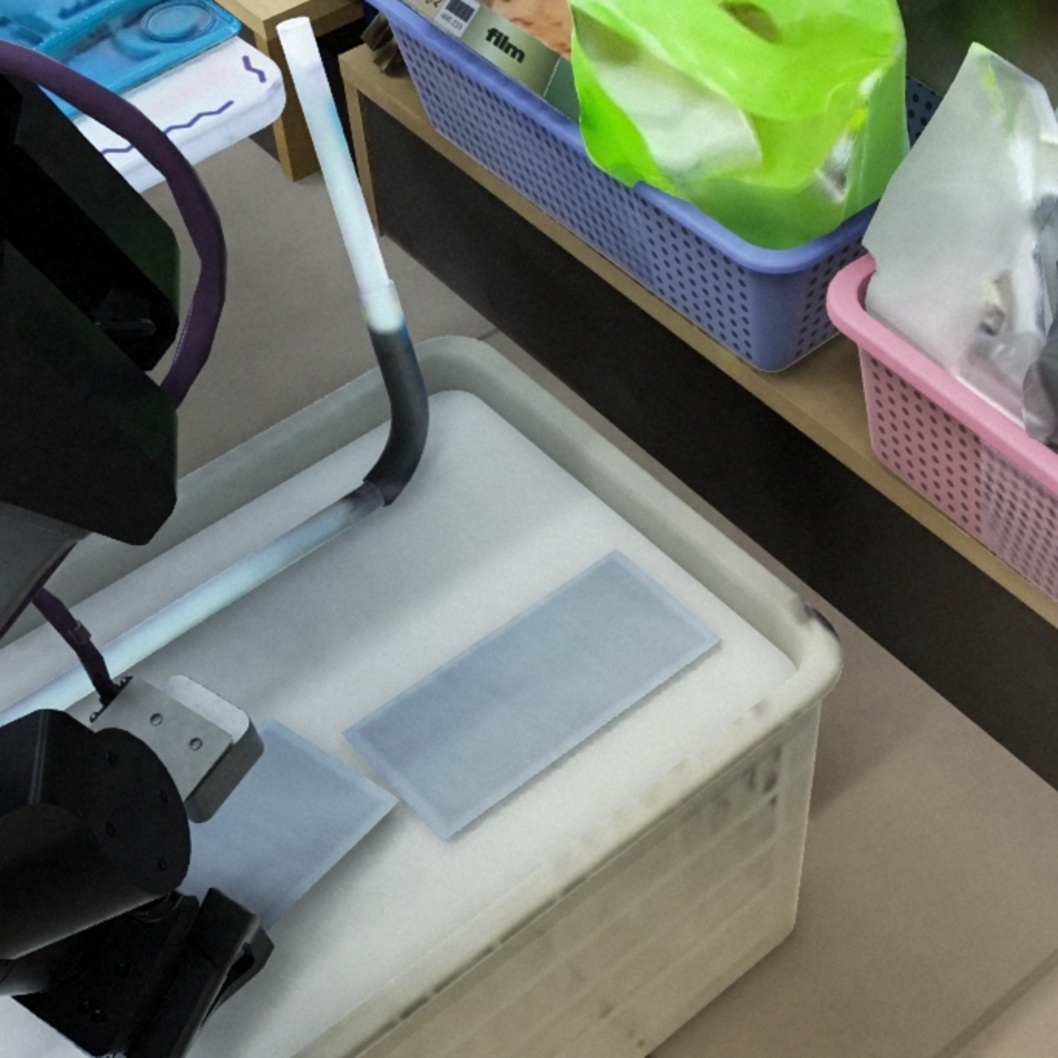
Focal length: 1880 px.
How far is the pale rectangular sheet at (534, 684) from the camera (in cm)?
92.0
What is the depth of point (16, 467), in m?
0.43
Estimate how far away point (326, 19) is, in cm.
142.9
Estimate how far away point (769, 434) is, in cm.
114.7
